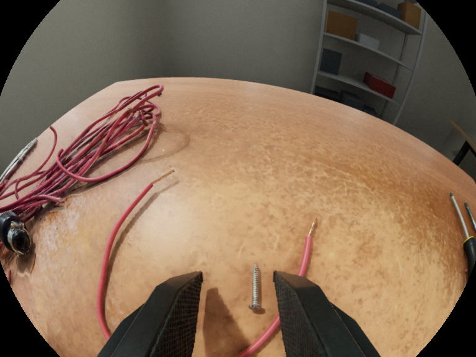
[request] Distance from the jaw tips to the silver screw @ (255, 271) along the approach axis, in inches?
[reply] 0.2 inches
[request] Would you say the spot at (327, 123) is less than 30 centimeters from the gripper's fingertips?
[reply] yes
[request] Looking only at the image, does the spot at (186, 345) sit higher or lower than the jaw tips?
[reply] lower
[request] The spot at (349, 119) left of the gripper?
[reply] no
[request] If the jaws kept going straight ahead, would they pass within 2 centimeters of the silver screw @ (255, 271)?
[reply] yes
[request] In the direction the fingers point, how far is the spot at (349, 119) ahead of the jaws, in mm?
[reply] 129 millimeters
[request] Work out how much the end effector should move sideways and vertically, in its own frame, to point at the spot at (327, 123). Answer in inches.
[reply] right by 4.1 inches / up by 3.9 inches
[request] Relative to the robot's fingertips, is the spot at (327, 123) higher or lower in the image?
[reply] higher
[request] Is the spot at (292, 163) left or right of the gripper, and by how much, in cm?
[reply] right by 4.4 centimeters
